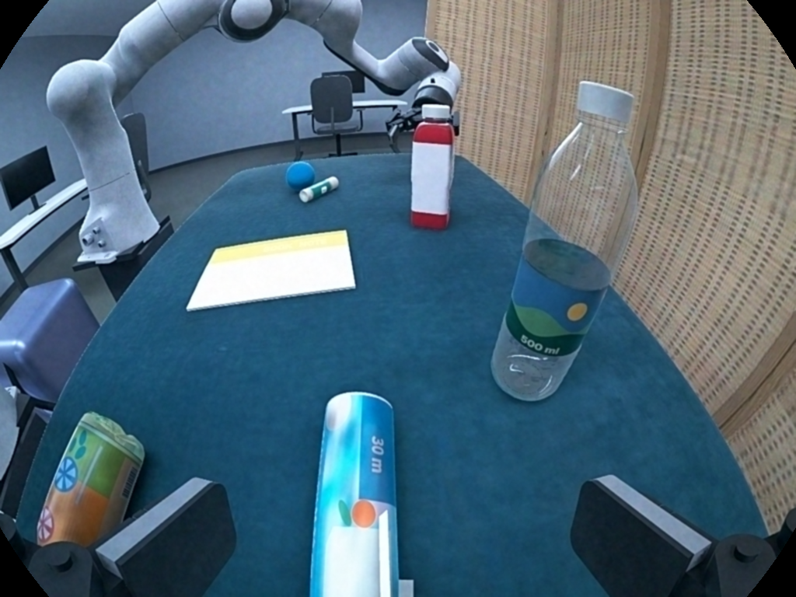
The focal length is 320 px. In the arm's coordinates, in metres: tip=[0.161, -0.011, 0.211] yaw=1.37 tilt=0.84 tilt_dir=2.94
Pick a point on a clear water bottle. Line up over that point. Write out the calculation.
Clear water bottle: at (537, 329)
Going straight down, the gripper lands at: (400, 559)
Error right in the picture ≈ 0.090 m
Error up in the picture ≈ 0.121 m
Picture right, in the arm's axes = (cos(yaw), sin(yaw)) = (cos(1.37), sin(1.37)) = (0.199, 0.980)
Picture up, in the arm's axes = (-sin(yaw), cos(yaw)) = (-0.980, 0.199)
Move = error right * picture right + error up * picture up = 0.090 * (0.199, 0.980) + 0.121 * (-0.980, 0.199) = (-0.101, 0.112) m
New position = tip + move = (0.161, -0.011) + (-0.101, 0.112) = (0.060, 0.101) m
Distance to move = sqrt((-0.101)^2 + 0.112^2) = 0.151 m
Lined up before moving (within 0.02 m)? 0.151 >= 0.02, so no
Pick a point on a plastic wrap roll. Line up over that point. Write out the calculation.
Plastic wrap roll: at (359, 487)
Going straight down, the gripper lands at: (400, 559)
Error right in the picture ≈ -0.022 m
Error up in the picture ≈ 0.036 m
Picture right, in the arm's axes = (cos(yaw), sin(yaw)) = (cos(1.37), sin(1.37)) = (0.199, 0.980)
Picture up, in the arm's axes = (-sin(yaw), cos(yaw)) = (-0.980, 0.199)
Move = error right * picture right + error up * picture up = -0.022 * (0.199, 0.980) + 0.036 * (-0.980, 0.199) = (-0.040, -0.014) m
New position = tip + move = (0.161, -0.011) + (-0.040, -0.014) = (0.121, -0.025) m
Distance to move = sqrt((-0.040)^2 + (-0.014)^2) = 0.042 m
Lined up before moving (within 0.02 m)? 0.042 >= 0.02, so no
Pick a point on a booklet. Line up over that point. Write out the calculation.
Booklet: at (325, 263)
Going straight down, the gripper lands at: (400, 559)
Error right in the picture ≈ -0.094 m
Error up in the picture ≈ 0.326 m
Picture right, in the arm's axes = (cos(yaw), sin(yaw)) = (cos(1.37), sin(1.37)) = (0.199, 0.980)
Picture up, in the arm's axes = (-sin(yaw), cos(yaw)) = (-0.980, 0.199)
Move = error right * picture right + error up * picture up = -0.094 * (0.199, 0.980) + 0.326 * (-0.980, 0.199) = (-0.338, -0.027) m
New position = tip + move = (0.161, -0.011) + (-0.338, -0.027) = (-0.177, -0.038) m
Distance to move = sqrt((-0.338)^2 + (-0.027)^2) = 0.339 m
Lined up before moving (within 0.02 m)? 0.339 >= 0.02, so no
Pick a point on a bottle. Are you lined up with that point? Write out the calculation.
Bottle: at (429, 209)
Going straight down, the gripper lands at: (400, 559)
Error right in the picture ≈ 0.048 m
Error up in the picture ≈ 0.430 m
Picture right, in the arm's axes = (cos(yaw), sin(yaw)) = (cos(1.37), sin(1.37)) = (0.199, 0.980)
Picture up, in the arm's axes = (-sin(yaw), cos(yaw)) = (-0.980, 0.199)
Move = error right * picture right + error up * picture up = 0.048 * (0.199, 0.980) + 0.430 * (-0.980, 0.199) = (-0.412, 0.133) m
New position = tip + move = (0.161, -0.011) + (-0.412, 0.133) = (-0.251, 0.122) m
Distance to move = sqrt((-0.412)^2 + 0.133^2) = 0.433 m
Lined up (within 0.02 m)? 0.433 >= 0.02, so no
